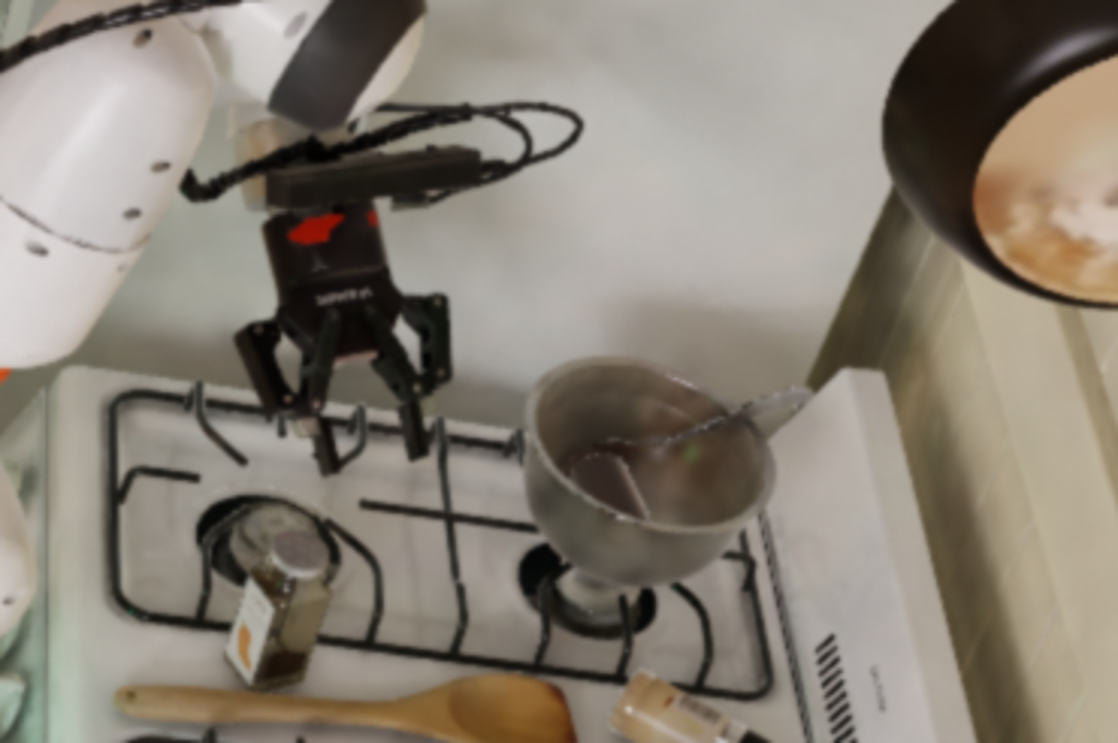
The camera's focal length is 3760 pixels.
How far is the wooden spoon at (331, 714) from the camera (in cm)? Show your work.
Real size ≈ 29.6 cm
Endpoints: (127, 714), (570, 714)
Size in the image = 570 - 127 = 443 px
Distance = focal length × real size / size in the image = 3760 × 29.6 / 443 = 251.2 cm
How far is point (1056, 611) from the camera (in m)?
2.489
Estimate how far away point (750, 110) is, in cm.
263.2
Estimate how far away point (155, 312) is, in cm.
269.7
